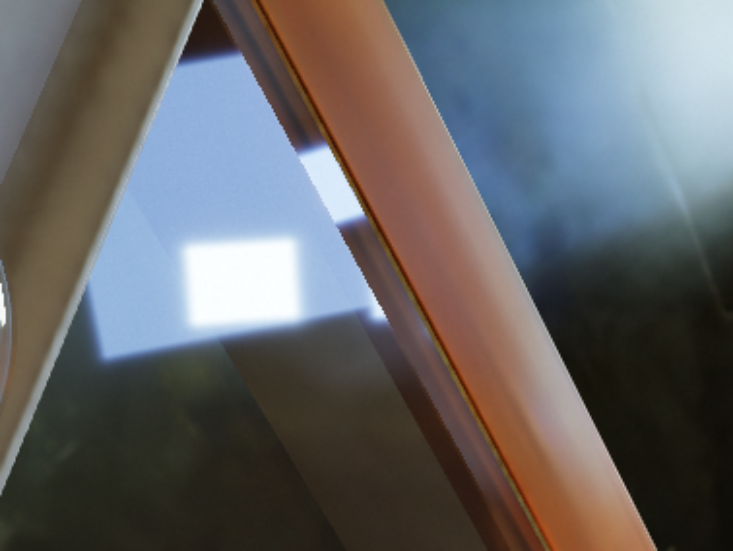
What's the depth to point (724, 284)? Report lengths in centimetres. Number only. 105
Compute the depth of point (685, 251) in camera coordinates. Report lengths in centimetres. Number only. 102
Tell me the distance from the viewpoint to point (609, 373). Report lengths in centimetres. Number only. 96
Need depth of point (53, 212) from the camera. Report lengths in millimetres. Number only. 287
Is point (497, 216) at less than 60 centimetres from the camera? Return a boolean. False
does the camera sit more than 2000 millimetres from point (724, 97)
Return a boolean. False
